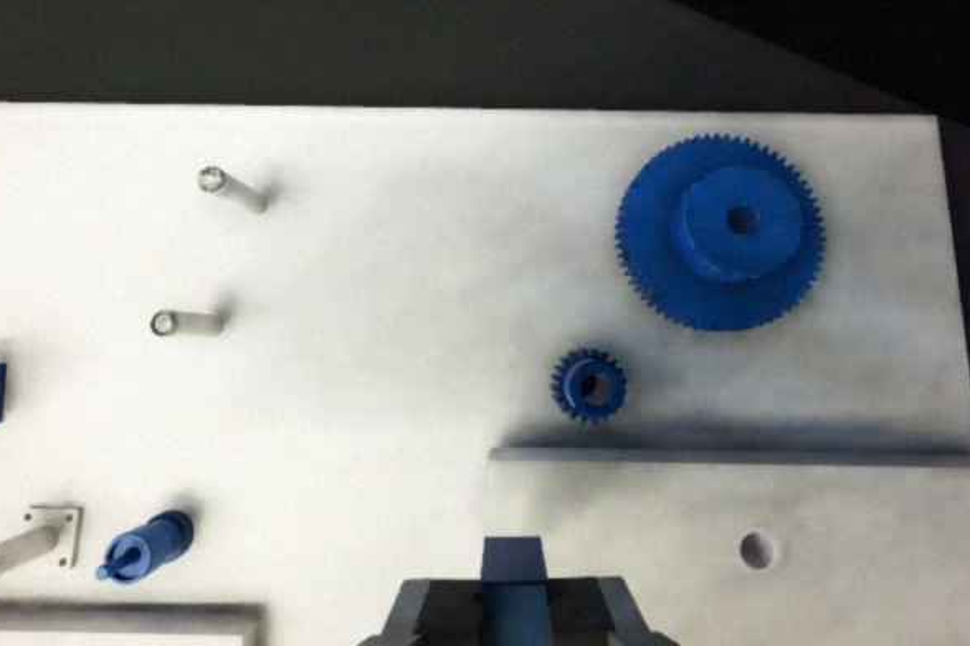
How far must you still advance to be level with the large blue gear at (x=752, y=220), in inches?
about 1.2 inches
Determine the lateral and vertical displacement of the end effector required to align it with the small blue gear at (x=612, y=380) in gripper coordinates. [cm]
2.7 centimetres right; 4.1 centimetres up
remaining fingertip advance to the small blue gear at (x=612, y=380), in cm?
about 2.7 centimetres
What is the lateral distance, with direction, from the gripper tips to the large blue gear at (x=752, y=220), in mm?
69 millimetres right
